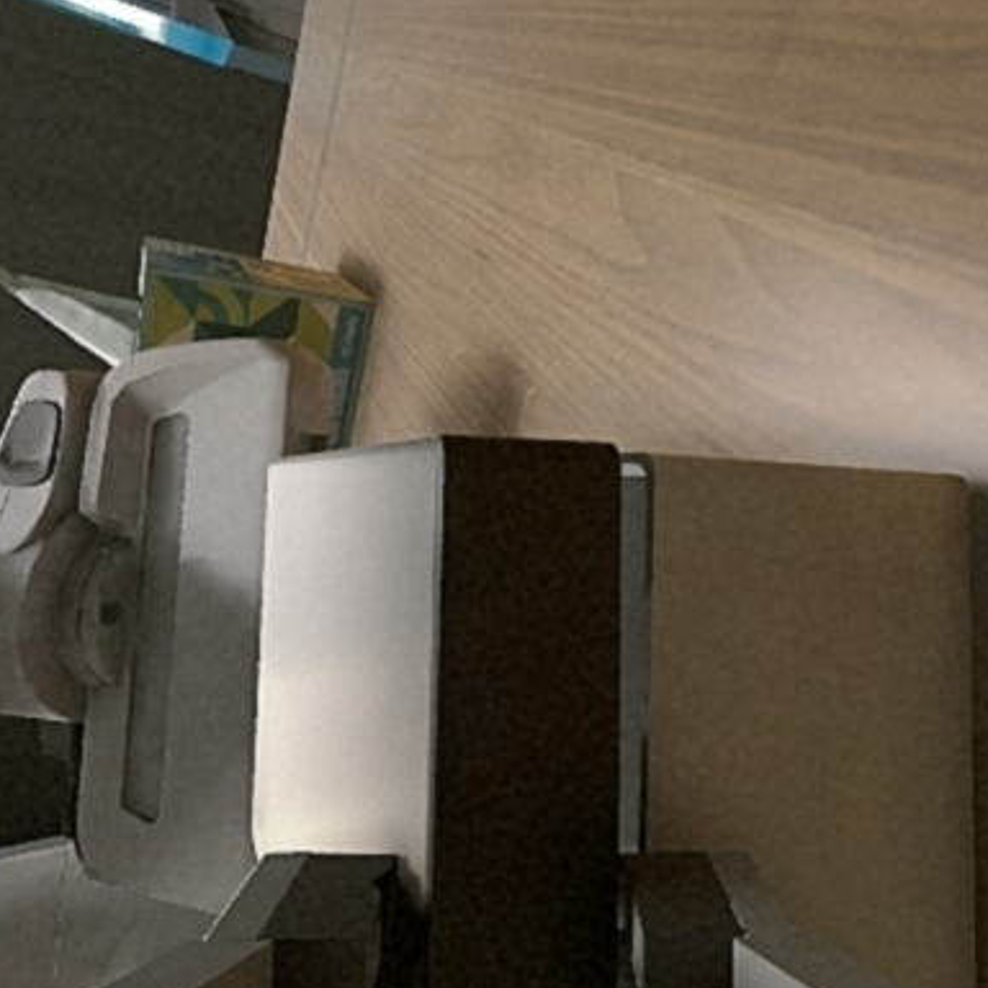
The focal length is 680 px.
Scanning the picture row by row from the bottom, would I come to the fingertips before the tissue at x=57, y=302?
Yes.
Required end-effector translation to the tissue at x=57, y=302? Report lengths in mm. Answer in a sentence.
It's 260 mm to the left, 149 mm up and 297 mm forward.
